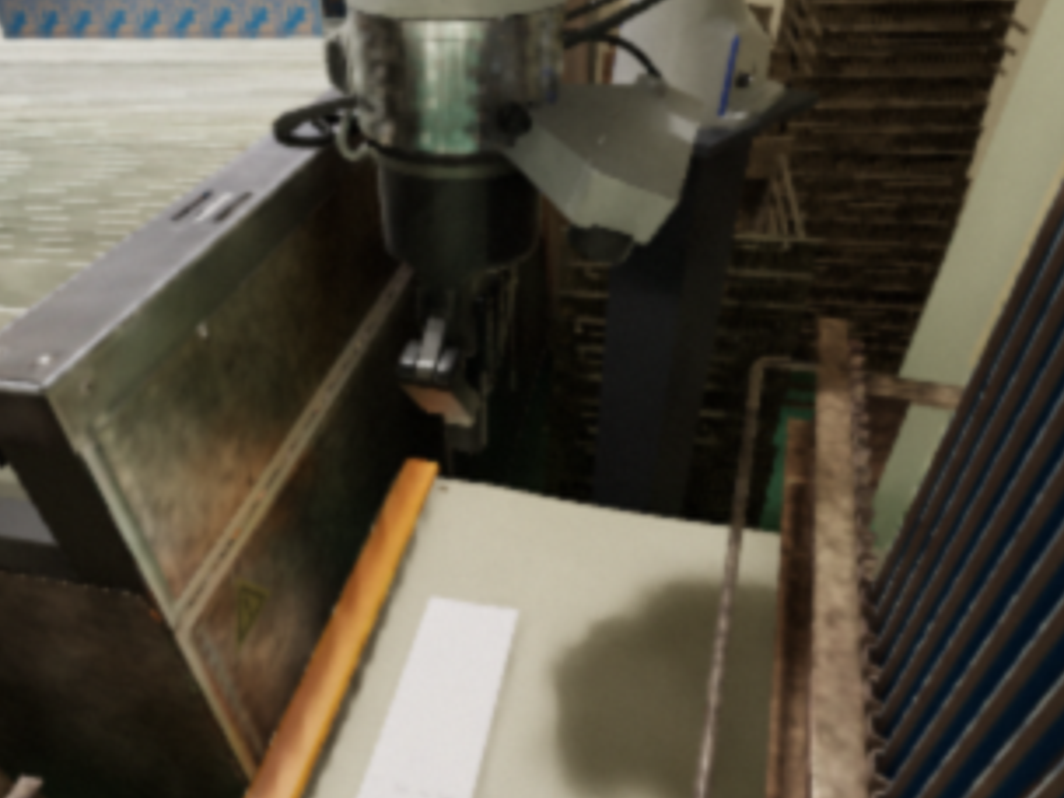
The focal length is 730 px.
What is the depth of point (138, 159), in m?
0.617
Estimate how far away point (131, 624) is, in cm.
45.9
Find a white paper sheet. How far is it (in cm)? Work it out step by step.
Location: (435, 764)
Edges: (382, 735), (479, 762)
Apparent span = √((479 − 382)² + (762 − 735)²) = 101 px
Real span ≈ 6.8 cm
Distance from the camera = focal length × real span / apparent span = 730 × 6.8 / 101 = 49.1 cm
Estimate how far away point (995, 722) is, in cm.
17.0
